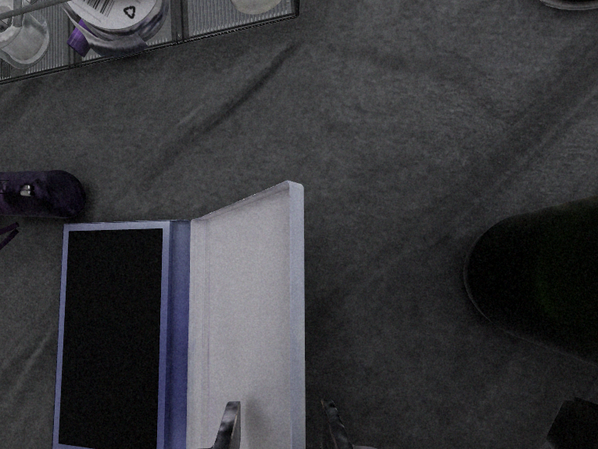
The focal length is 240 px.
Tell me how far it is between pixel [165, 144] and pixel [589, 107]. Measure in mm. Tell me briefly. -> As the crow flies, pixel [165, 144] to pixel [589, 107] is 313 millimeters.
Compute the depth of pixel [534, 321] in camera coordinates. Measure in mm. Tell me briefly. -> From the lens, pixel [534, 321] is about 122 millimeters away.
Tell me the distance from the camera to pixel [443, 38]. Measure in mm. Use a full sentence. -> From the look of it, pixel [443, 38] is 211 millimeters from the camera.
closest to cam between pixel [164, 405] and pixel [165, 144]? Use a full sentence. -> For pixel [164, 405] versus pixel [165, 144], closer to the camera is pixel [164, 405].
